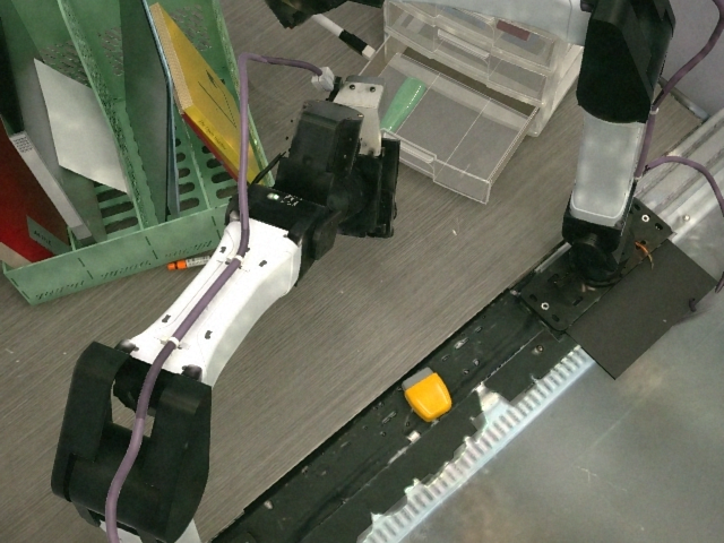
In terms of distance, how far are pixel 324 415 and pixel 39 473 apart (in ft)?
1.070

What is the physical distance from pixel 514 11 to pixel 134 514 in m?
0.489

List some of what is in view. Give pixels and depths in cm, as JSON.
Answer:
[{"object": "book", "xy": [218, 109], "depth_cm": 113.0}, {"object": "light grey sheet", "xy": [69, 122], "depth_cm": 106.0}]

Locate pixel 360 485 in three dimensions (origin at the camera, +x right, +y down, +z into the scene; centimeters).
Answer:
(-0.2, 23.6, 104.8)

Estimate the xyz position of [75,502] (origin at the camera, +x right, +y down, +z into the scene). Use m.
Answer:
(-0.202, 0.163, 0.669)

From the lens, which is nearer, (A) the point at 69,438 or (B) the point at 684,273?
(A) the point at 69,438

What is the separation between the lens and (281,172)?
2.751 feet

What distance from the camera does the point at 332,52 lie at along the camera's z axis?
1301mm

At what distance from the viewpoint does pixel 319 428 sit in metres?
1.080

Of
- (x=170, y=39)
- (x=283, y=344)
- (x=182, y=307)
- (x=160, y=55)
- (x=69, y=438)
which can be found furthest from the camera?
(x=283, y=344)

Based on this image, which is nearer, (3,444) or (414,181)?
(3,444)

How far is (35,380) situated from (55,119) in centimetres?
30.8

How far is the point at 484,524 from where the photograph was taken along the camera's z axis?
102.5 cm

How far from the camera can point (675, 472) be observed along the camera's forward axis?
41.04 inches

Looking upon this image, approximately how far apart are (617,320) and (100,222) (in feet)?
2.079

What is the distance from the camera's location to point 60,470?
0.655m

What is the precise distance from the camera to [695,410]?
3.513 feet

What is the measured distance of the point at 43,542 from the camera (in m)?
1.036
